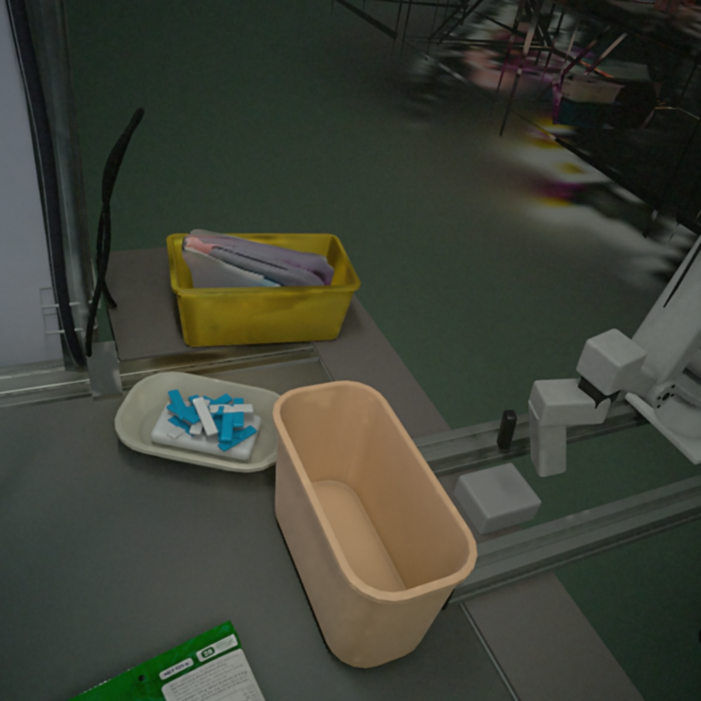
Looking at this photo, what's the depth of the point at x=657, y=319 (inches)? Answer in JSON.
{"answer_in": 20.3}

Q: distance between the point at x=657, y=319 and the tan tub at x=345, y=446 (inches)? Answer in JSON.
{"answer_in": 10.9}

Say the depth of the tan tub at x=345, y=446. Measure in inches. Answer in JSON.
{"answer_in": 22.2}

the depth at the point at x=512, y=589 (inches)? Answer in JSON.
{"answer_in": 21.0}

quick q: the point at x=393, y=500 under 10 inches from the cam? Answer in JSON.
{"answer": false}

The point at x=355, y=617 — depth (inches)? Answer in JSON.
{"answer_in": 16.3}

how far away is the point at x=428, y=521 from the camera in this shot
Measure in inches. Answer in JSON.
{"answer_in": 18.4}

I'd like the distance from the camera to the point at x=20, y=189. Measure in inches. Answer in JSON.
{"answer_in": 21.7}

